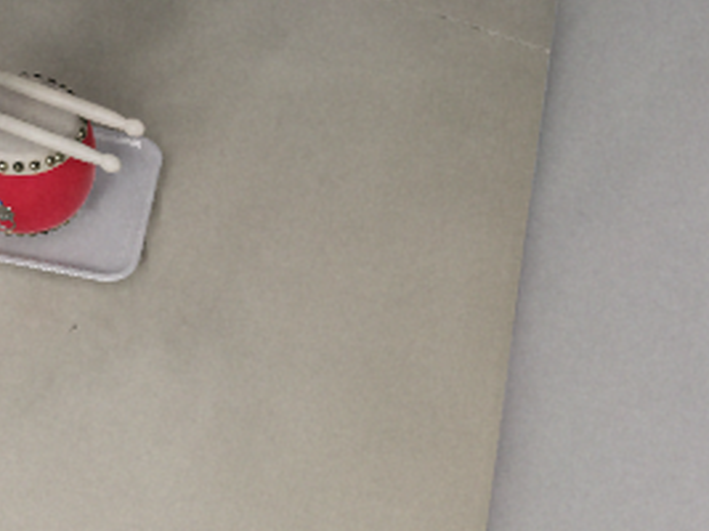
farther from viewpoint point x=402, y=327 vs point x=176, y=487: Point x=402, y=327.
real distance point x=184, y=521 to point x=150, y=511: 2.8 cm.
point x=25, y=410 compared to point x=70, y=256, nearer: Point x=25, y=410.
true distance point x=176, y=487 to point x=418, y=341: 27.8 cm.
camera range to point x=418, y=341: 67.0 cm.
camera-to-point x=184, y=521 distance: 48.8 cm.
point x=150, y=511 z-depth: 48.3 cm.
